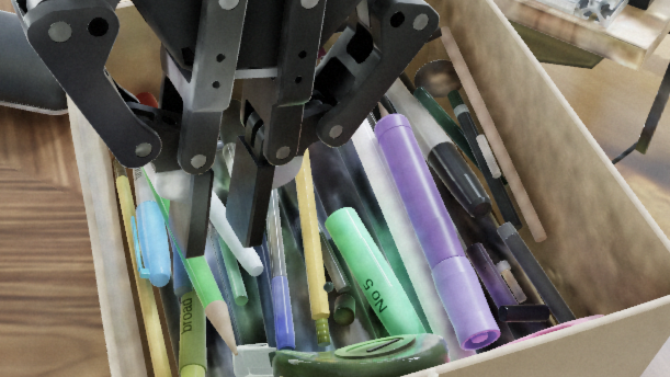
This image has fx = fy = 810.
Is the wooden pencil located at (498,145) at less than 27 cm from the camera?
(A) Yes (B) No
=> B
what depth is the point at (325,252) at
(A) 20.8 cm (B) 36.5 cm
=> B
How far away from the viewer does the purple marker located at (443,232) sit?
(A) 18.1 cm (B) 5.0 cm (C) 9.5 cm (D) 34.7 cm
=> D
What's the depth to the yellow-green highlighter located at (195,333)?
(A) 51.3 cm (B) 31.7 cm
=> B
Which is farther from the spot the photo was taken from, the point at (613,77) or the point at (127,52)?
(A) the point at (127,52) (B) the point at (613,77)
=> B
